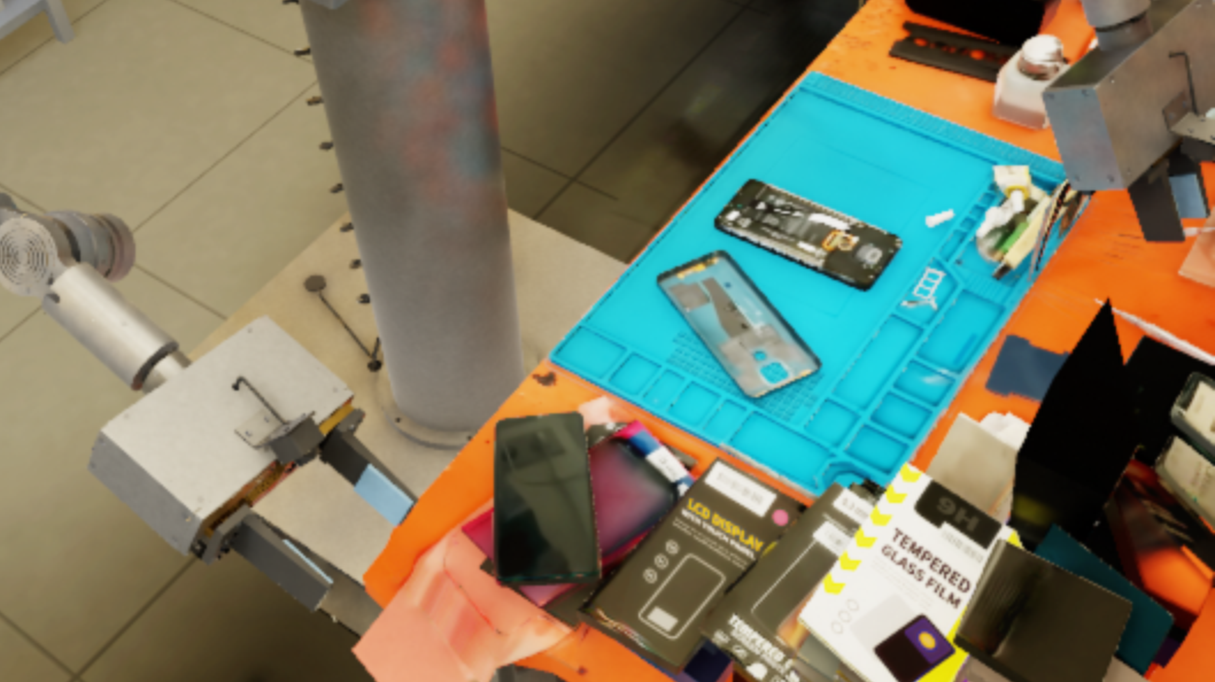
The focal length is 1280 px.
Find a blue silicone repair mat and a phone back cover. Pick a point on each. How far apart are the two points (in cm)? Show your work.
Blue silicone repair mat: pixel (846, 409), depth ≈ 106.4 cm
Phone back cover: pixel (713, 320), depth ≈ 113.6 cm
Difference across the image ≈ 12.5 cm
Depth difference = 113.6 − 106.4 = 7.2 cm
Straight-line distance = √(difference across the image² + depth difference²) = √(12.5² + 7.2²) = 14.4 cm
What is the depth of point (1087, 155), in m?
0.931
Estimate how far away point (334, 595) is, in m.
1.531
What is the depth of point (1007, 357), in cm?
108.3
